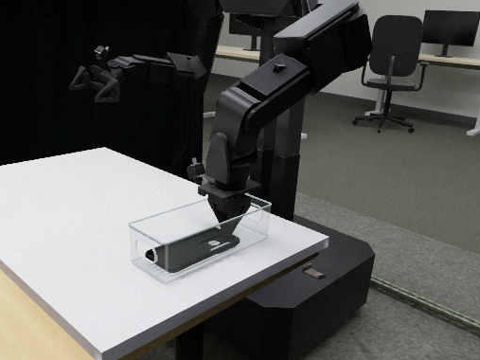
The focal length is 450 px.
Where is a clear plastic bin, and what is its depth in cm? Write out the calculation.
Location: (196, 229)
Endpoints: (131, 258), (269, 214)
Apparent span = sqrt((269 - 131)^2 + (258 - 214)^2) = 145 px
Real span ≈ 26.0 cm
Depth = focal length * real span / apparent span = 450 * 26.0 / 145 = 80.7 cm
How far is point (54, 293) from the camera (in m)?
0.665
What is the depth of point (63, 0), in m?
1.867
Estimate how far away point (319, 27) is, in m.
0.742
